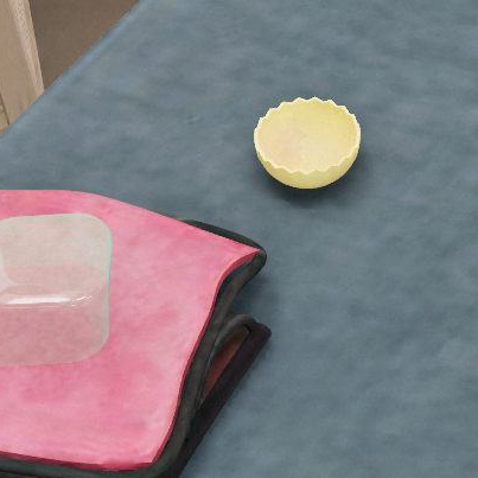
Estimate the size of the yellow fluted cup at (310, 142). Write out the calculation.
Physical size ~ 4.5 cm
Opposite edges: (255, 142), (359, 142)
Apparent size = 359 - 255 = 104 px
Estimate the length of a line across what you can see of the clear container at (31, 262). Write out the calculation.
Physical size ~ 5.9 cm
Opposite edges: (39, 215), (39, 364)
Apparent size = 364 - 215 = 149 px
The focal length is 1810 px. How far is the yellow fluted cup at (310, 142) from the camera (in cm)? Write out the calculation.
Distance = focal length * physical size / apparent size = 1810 * 4.5 / 104 = 78.3 cm
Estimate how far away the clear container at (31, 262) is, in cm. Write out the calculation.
Distance = focal length * physical size / apparent size = 1810 * 5.9 / 149 = 71.7 cm
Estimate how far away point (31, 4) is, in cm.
205.7
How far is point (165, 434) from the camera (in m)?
0.688
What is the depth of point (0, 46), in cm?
168.3
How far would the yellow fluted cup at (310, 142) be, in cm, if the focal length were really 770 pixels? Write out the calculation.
Distance = focal length * physical size / apparent size = 770 * 4.5 / 104 = 33.3 cm
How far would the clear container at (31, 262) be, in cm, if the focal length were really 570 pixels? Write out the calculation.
Distance = focal length * physical size / apparent size = 570 * 5.9 / 149 = 22.6 cm
